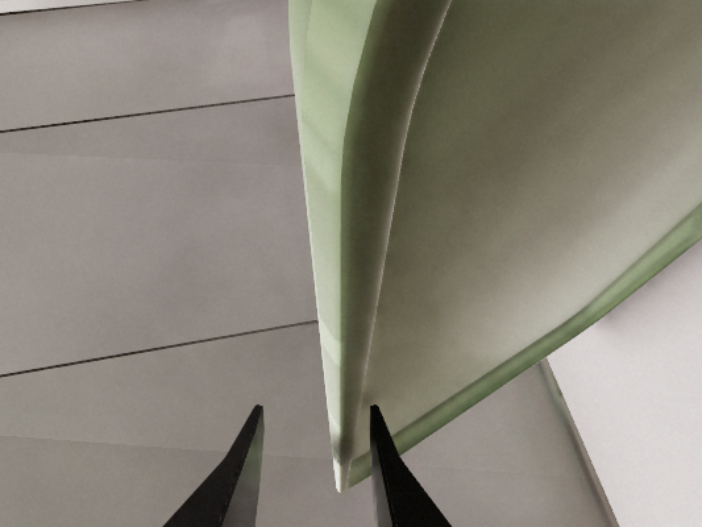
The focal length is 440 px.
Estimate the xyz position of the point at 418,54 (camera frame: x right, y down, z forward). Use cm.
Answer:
(0.3, -1.1, 2.3)

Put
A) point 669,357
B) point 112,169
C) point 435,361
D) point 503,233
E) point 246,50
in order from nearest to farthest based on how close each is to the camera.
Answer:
point 503,233 → point 435,361 → point 669,357 → point 112,169 → point 246,50

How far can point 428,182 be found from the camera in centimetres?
6.3

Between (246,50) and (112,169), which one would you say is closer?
(112,169)

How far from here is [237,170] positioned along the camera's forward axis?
2.084 ft

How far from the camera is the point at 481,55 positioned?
48mm

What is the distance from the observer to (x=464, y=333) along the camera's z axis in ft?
0.56

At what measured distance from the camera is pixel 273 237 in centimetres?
57.9

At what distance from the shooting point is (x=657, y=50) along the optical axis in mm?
71

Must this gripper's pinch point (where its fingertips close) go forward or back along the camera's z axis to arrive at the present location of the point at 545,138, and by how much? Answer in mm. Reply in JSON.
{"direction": "back", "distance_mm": 93}

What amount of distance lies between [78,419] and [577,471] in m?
0.53

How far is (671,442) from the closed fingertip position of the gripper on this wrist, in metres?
0.30

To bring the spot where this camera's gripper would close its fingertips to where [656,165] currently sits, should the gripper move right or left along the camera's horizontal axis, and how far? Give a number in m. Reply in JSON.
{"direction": "right", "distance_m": 0.101}

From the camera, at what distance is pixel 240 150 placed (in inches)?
25.80

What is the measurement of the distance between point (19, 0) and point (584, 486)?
1.26 m

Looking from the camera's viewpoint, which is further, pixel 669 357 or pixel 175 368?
pixel 175 368

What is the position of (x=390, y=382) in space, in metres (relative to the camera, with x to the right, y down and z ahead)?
(0.015, 0.044, 0.164)

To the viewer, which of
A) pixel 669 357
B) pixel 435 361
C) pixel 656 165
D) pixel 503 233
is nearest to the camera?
pixel 503 233

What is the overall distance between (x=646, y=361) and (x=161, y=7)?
3.478 ft

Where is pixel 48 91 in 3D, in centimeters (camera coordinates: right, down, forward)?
(-52.1, -29.6, 74.0)

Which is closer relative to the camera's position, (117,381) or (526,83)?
(526,83)

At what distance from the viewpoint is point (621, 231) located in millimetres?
182

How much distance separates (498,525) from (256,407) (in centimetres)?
37.3

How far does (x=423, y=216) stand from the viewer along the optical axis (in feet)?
0.23

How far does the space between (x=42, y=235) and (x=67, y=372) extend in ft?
0.68

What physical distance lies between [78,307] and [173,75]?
45.1 cm

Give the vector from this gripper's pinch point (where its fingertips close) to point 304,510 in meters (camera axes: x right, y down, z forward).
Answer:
(-0.032, 0.182, 0.260)
